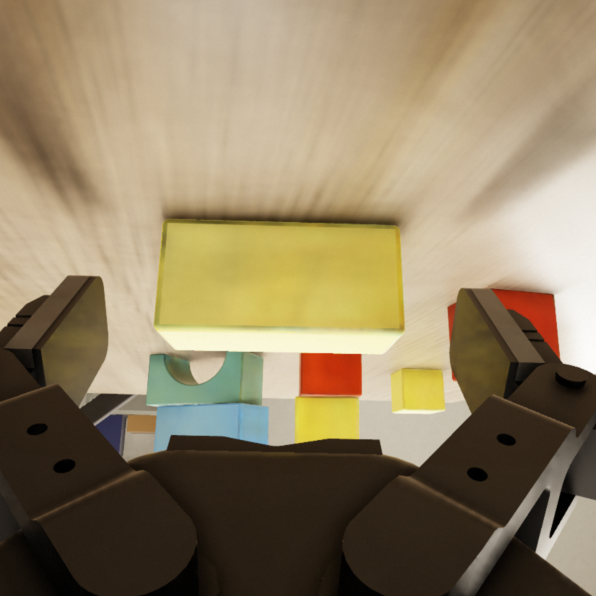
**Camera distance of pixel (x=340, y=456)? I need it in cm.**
8.6 centimeters

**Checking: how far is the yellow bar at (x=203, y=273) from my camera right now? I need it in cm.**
15.0 centimeters

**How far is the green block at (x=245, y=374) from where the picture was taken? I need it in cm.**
34.4 centimeters

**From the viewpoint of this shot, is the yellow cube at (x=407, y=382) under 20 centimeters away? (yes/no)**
no

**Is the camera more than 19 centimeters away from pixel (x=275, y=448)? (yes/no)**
no

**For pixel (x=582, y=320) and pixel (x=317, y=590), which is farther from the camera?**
pixel (x=582, y=320)

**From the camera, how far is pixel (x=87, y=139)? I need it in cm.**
11.7 centimeters

